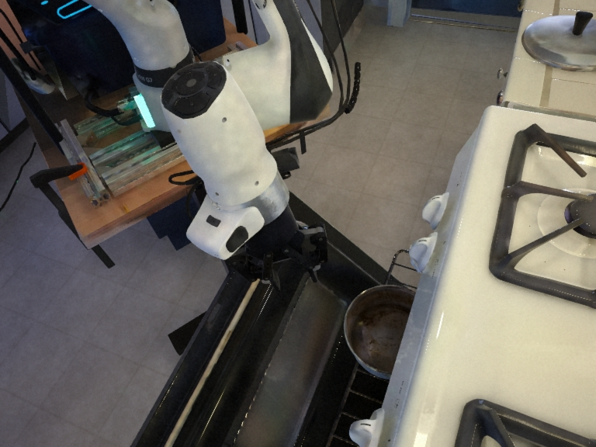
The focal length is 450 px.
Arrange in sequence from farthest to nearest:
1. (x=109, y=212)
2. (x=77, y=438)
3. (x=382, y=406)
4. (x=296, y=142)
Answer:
1. (x=296, y=142)
2. (x=77, y=438)
3. (x=109, y=212)
4. (x=382, y=406)

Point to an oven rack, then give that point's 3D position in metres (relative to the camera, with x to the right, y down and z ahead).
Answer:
[353,374], at (0.096, 0.261, 0.775)

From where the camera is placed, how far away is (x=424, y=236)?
5.396 feet

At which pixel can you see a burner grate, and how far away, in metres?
(509, 195), 0.575 metres

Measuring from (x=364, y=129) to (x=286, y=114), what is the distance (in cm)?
157.0

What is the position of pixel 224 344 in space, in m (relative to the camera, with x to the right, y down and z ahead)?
(-0.137, 0.225, 0.836)

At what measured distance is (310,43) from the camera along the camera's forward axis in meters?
0.483

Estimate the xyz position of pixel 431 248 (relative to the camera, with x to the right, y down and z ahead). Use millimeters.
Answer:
(176, 33, 591)

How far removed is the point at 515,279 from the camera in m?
0.503

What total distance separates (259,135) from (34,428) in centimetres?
137.4

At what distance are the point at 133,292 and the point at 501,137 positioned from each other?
1.367 meters

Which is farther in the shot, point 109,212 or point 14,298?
point 14,298

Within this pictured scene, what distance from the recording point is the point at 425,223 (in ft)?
5.504

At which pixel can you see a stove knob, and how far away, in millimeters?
[363, 427], 469 millimeters

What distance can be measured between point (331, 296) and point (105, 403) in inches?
34.49

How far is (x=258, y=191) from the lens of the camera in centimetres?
49.1

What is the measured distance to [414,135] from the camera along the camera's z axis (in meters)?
1.970

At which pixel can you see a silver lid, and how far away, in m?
[556,44], 0.732 m

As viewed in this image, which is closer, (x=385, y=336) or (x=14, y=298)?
(x=385, y=336)

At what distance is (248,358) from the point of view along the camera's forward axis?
82.0 cm

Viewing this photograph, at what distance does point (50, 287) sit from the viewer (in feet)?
5.481
